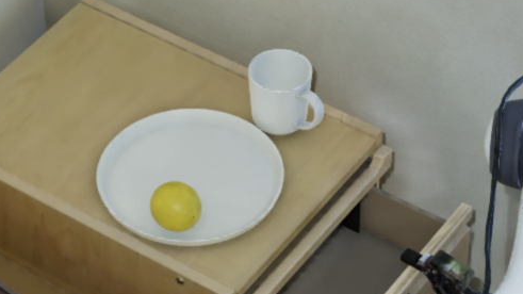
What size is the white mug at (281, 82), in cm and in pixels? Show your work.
Physical size ≈ 12.3 cm
Opposite edges: (275, 49), (292, 132)
Size in pixels = √((292 - 275)² + (132 - 49)²) = 85 px
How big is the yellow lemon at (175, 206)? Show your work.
Physical size ≈ 7.1 cm
Opposite edges: (150, 206), (202, 206)
Size in pixels = 202 - 150 = 52 px
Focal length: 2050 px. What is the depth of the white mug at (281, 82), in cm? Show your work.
Depth = focal length × physical size / size in pixels = 2050 × 12.3 / 85 = 296.6 cm
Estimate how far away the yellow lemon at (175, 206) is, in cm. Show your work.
Depth = focal length × physical size / size in pixels = 2050 × 7.1 / 52 = 279.9 cm
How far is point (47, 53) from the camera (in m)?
3.10
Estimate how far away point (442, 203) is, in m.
3.16
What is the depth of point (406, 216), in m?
3.00
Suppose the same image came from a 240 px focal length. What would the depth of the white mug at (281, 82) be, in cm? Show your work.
Depth = focal length × physical size / size in pixels = 240 × 12.3 / 85 = 34.7 cm
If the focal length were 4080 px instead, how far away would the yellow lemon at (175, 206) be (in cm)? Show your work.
Depth = focal length × physical size / size in pixels = 4080 × 7.1 / 52 = 557.1 cm
